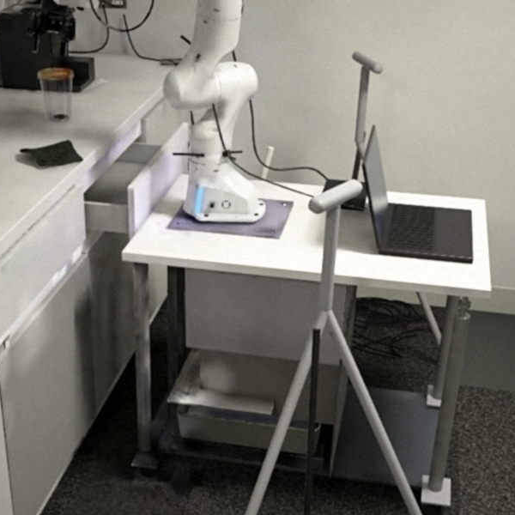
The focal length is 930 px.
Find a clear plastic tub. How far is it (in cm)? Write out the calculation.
Pixel: (51, 93)
Edge pixels: (55, 77), (55, 121)
Size in the image = 121 - 77 = 44 px
True size ≈ 13.1 cm
Distance = focal length · true size / size in the image = 930 · 13.1 / 44 = 276.9 cm
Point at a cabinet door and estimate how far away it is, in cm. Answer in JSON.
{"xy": [36, 357], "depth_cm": 223.8}
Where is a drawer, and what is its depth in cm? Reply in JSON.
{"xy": [39, 242], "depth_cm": 217.9}
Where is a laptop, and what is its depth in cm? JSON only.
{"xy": [397, 233], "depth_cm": 241.1}
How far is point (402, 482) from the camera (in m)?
2.10
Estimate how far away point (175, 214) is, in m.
2.57
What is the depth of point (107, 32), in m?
3.44
